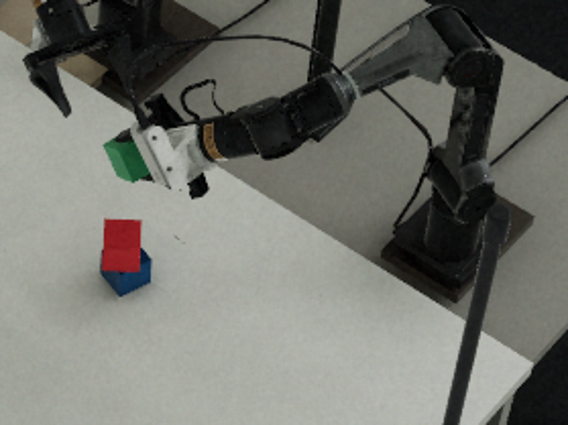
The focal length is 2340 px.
Q: How far away from the viewer does pixel (526, 253) sit? Answer in m. Round it. Number only.
A: 3.3
Q: what depth is pixel (96, 90) at
Answer in m. Round it. Number only.
A: 3.5
Q: how far is it pixel (222, 80) to the red cube located at (125, 240)
Answer in m. Round it. Number only.
A: 0.5
Q: The red cube located at (125, 240) is how far from the camera? Answer in m. Round it. Number only.
A: 3.1
Q: Estimate depth: pixel (100, 64). Answer in m. Round it. Number only.
A: 3.5
Q: What's the camera's distance to pixel (222, 80)? Answer in m. Round it. Number only.
A: 3.5
Q: State how much farther from the camera pixel (389, 157) is than pixel (393, 55). Answer in m. Round it. Number only.
A: 0.5
Q: At what distance from the camera does pixel (265, 411) appear? Answer in m. Round it. Number only.
A: 3.0
